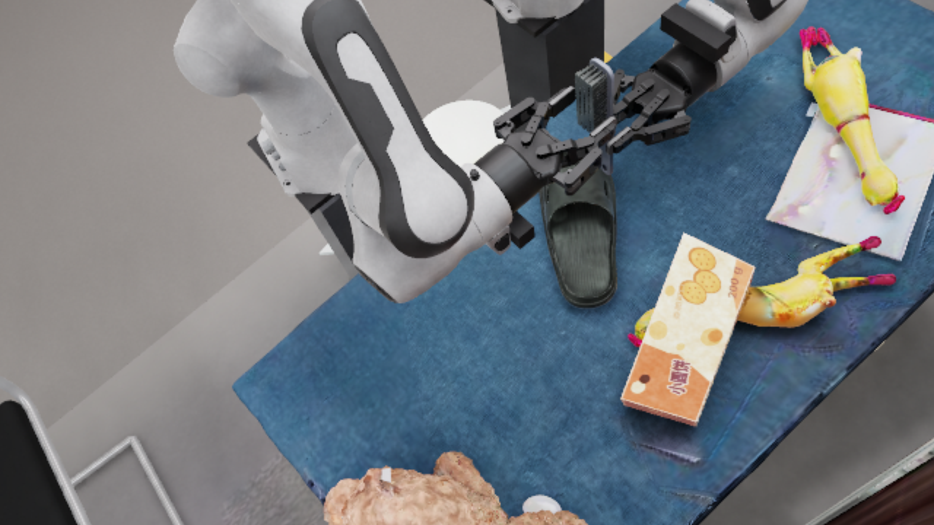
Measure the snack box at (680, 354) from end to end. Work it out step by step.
Real size ≈ 22.6 cm
Opposite edges: (657, 415), (720, 250)
Size in the image = √((720 - 657)² + (415 - 250)²) = 177 px
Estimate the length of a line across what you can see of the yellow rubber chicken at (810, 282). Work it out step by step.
Real size ≈ 6.8 cm
Opposite edges: (801, 262), (823, 310)
Size in the image = √((823 - 801)² + (310 - 262)²) = 53 px
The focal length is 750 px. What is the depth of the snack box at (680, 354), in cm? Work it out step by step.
Depth = focal length × real size / size in the image = 750 × 22.6 / 177 = 95.8 cm
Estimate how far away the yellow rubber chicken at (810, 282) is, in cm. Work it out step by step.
Depth = focal length × real size / size in the image = 750 × 6.8 / 53 = 96.2 cm
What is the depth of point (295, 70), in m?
1.036
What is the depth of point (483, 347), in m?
1.098
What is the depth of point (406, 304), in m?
1.152
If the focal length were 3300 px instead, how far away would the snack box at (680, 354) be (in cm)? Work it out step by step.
Depth = focal length × real size / size in the image = 3300 × 22.6 / 177 = 421.4 cm
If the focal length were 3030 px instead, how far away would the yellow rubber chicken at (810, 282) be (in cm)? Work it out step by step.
Depth = focal length × real size / size in the image = 3030 × 6.8 / 53 = 388.8 cm
